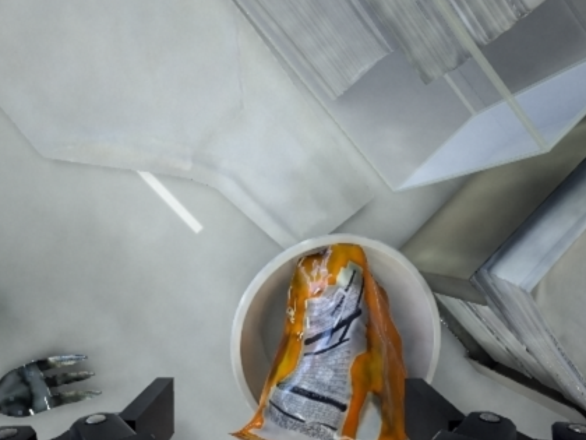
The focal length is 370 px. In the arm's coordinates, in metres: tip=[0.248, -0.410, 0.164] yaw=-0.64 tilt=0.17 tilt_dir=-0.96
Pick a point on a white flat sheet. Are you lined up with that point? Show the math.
White flat sheet: pixel (175, 90)
Going straight down, the gripper lands at: (258, 318)
Gap right in the picture ~ -0.062 m
Gap up in the picture ~ 0.176 m
Picture right, in the arm's axes = (cos(yaw), sin(yaw)) = (cos(-0.64), sin(-0.64)) = (0.802, -0.597)
Picture up, in the arm's axes = (-sin(yaw), cos(yaw)) = (0.597, 0.802)
Move = gap right * picture right + gap up * picture up = -0.062 * (0.802, -0.597) + 0.176 * (0.597, 0.802) = (0.055, 0.178) m
Target = tip + move = (0.248, -0.410) + (0.055, 0.178) = (0.303, -0.232) m
Distance to move = sqrt(0.055**2 + 0.178**2) = 0.186 m
Lined up (within 0.02 m)? 0.186 >= 0.02, so no
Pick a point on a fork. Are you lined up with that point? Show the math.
Fork: pixel (23, 400)
Going straight down, the gripper lands at: (258, 318)
Gap right in the picture ~ -0.175 m
Gap up in the picture ~ -0.059 m
Picture right, in the arm's axes = (cos(yaw), sin(yaw)) = (cos(-0.64), sin(-0.64)) = (0.802, -0.597)
Picture up, in the arm's axes = (-sin(yaw), cos(yaw)) = (0.597, 0.802)
Move = gap right * picture right + gap up * picture up = -0.175 * (0.802, -0.597) + (-0.059) * (0.597, 0.802) = (-0.176, 0.057) m
Target = tip + move = (0.248, -0.410) + (-0.176, 0.057) = (0.072, -0.353) m
Distance to move = sqrt((-0.176)**2 + 0.057**2) = 0.185 m
Lined up (within 0.02 m)? 0.185 >= 0.02, so no
